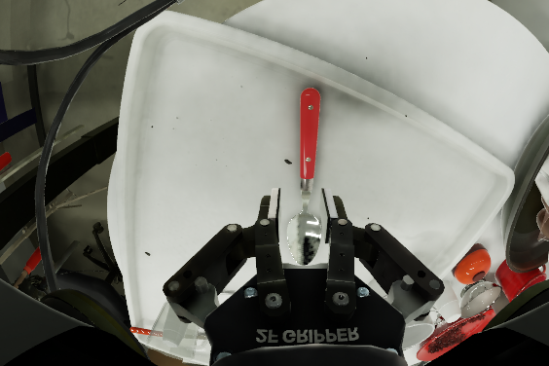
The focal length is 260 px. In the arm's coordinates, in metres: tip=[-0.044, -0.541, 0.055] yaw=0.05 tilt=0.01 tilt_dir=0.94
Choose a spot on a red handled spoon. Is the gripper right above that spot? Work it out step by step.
Red handled spoon: at (304, 224)
Spot straight below the gripper: (298, 159)
Gap right in the image ≈ 0.007 m
Gap up in the image ≈ -0.078 m
Image right, in the arm's axes = (cos(yaw), sin(yaw)) = (cos(0.05), sin(0.05)) = (0.999, 0.050)
Image up, in the arm's axes = (-sin(yaw), cos(yaw)) = (-0.050, 0.999)
Move = gap right × image right + gap up × image up = 0.007 × (0.999, 0.050) + (-0.078) × (-0.050, 0.999) = (0.011, -0.078) m
Goal = tip + move = (-0.044, -0.541) + (0.011, -0.078) = (-0.033, -0.619) m
Length of the move = √(0.011² + (-0.078)²) = 0.079 m
Lined up (within 0.02 m)? 0.079 ≥ 0.02, so no
